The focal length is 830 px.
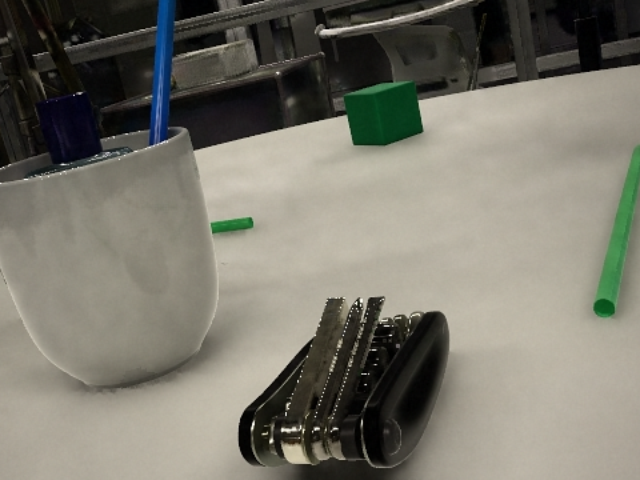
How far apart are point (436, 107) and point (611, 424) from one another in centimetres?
70.1

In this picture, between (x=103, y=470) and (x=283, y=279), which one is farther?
(x=283, y=279)

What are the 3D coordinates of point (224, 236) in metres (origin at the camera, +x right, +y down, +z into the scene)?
(-0.065, -0.002, 0.565)

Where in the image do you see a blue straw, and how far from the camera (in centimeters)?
[166,67], 37.6 centimeters

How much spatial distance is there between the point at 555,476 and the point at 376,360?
62 millimetres

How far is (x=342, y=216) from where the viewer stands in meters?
0.549

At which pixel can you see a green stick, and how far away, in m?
(628, 202), 0.423 m

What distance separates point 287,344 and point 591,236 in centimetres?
16.1

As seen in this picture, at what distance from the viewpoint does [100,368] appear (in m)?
0.337

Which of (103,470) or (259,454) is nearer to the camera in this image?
(259,454)

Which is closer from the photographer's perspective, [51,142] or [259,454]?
[259,454]

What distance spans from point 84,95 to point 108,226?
0.217 ft

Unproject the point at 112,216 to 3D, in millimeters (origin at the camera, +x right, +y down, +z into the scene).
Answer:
(-79, -9, 314)

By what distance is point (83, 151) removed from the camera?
345 millimetres

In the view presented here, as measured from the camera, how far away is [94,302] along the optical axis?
32.1 centimetres

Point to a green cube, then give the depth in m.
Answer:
(399, 108), 0.765 m

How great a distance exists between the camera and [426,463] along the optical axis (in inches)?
9.79

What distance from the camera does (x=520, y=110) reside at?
0.788 metres

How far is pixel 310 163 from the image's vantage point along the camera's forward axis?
2.493 feet

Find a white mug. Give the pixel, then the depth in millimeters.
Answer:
(151, 263), 325 millimeters

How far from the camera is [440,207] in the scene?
20.45 inches
